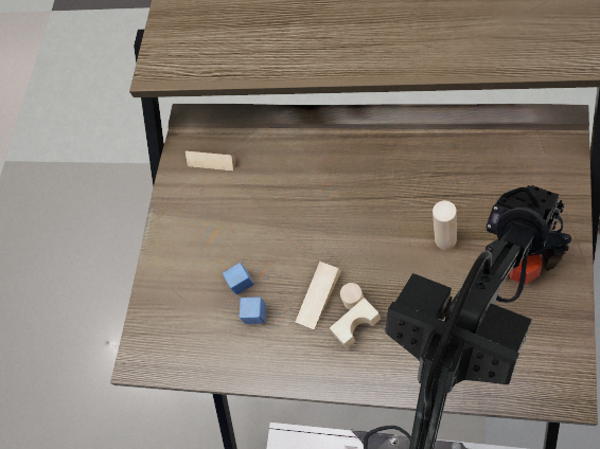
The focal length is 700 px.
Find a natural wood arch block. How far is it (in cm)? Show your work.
Location: (347, 337)
Opposite edges: (337, 338), (373, 307)
Size in pixels = sqrt((373 - 337)^2 + (338 - 307)^2) = 48 px
Actual size: about 6.2 cm
Depth = focal length * actual size / size in pixels = 700 * 6.2 / 48 = 90.4 cm
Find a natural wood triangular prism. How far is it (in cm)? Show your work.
Location: (206, 159)
Opposite edges: (186, 158), (235, 163)
Size in pixels = sqrt((235 - 186)^2 + (163 - 158)^2) = 49 px
Actual size: about 7.8 cm
Depth = focal length * actual size / size in pixels = 700 * 7.8 / 49 = 111.4 cm
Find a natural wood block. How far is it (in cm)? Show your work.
Location: (304, 317)
Opposite edges: (305, 327), (330, 266)
Size in pixels = sqrt((330 - 305)^2 + (327 - 266)^2) = 66 px
Actual size: about 9.0 cm
Depth = focal length * actual size / size in pixels = 700 * 9.0 / 66 = 95.5 cm
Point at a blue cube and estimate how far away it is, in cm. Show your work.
Location: (239, 276)
Opposite edges: (231, 267), (244, 290)
Size in pixels = sqrt((244 - 231)^2 + (290 - 267)^2) = 26 px
Actual size: about 3.8 cm
Depth = focal length * actual size / size in pixels = 700 * 3.8 / 26 = 102.3 cm
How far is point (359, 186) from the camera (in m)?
1.007
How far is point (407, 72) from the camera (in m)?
0.908
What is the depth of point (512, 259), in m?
0.632
